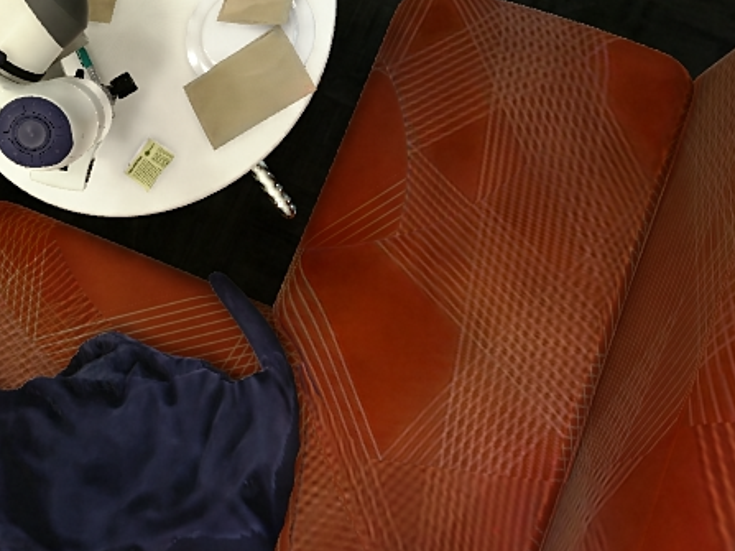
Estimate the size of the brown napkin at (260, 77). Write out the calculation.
Actual span ≈ 16.6 cm
Opposite edges: (196, 116), (299, 55)
Apparent span = √((299 − 196)² + (116 − 55)²) = 120 px
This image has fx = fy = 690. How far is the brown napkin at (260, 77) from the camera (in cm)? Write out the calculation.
Distance = focal length × actual span ÷ apparent span = 690 × 16.6 ÷ 120 = 95.5 cm
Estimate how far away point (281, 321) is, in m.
1.163
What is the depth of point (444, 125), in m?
1.178
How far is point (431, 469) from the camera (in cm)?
107.7
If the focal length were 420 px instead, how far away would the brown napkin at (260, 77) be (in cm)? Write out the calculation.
Distance = focal length × actual span ÷ apparent span = 420 × 16.6 ÷ 120 = 58.1 cm
